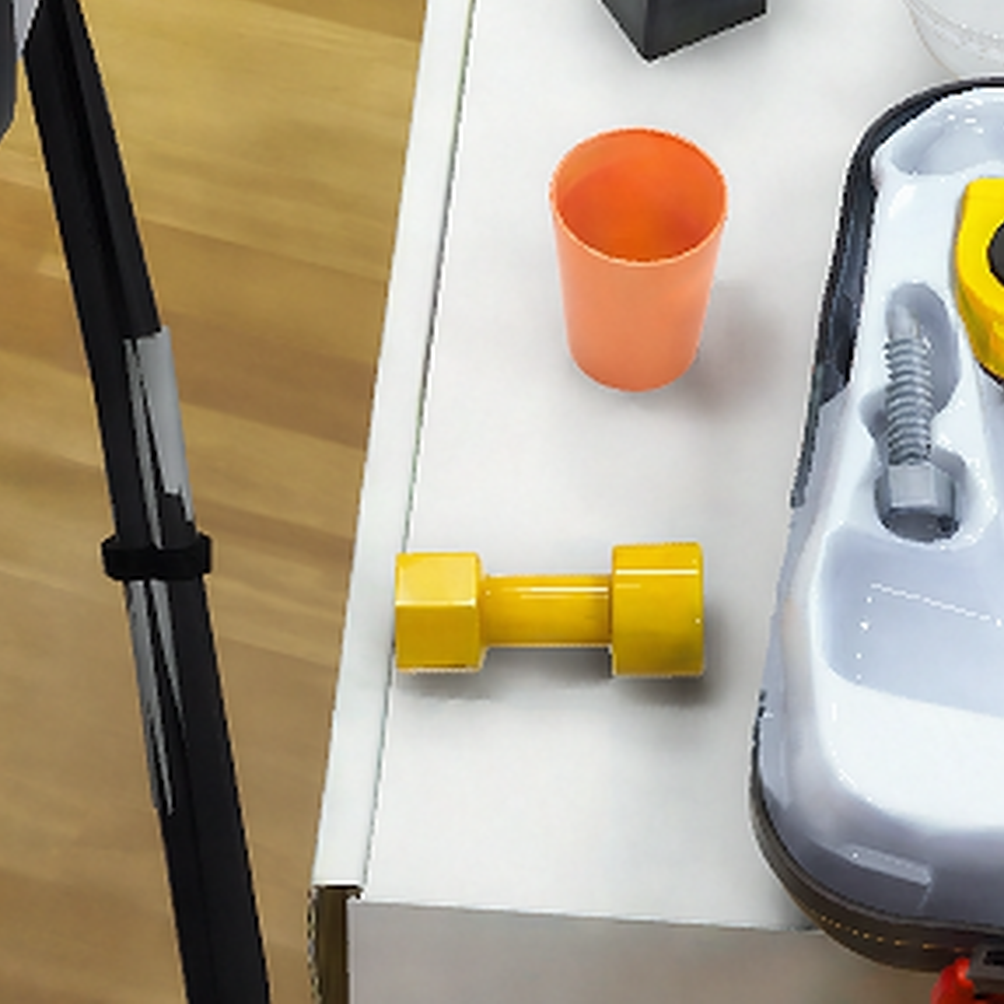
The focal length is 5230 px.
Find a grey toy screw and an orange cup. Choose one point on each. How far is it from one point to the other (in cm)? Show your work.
Grey toy screw: at (900, 484), depth ~ 111.5 cm
Orange cup: at (638, 285), depth ~ 116.1 cm
Gap in the image plane ~ 7.0 cm
Depth gap = 116.1 - 111.5 = 4.6 cm
Straight-line distance = sqrt(gap in the image plane**2 + depth gap**2) = sqrt(7.0**2 + 4.6**2) = 8.4 cm
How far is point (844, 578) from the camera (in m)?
1.111
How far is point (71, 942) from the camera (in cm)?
123.1
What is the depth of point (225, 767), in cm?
65.4
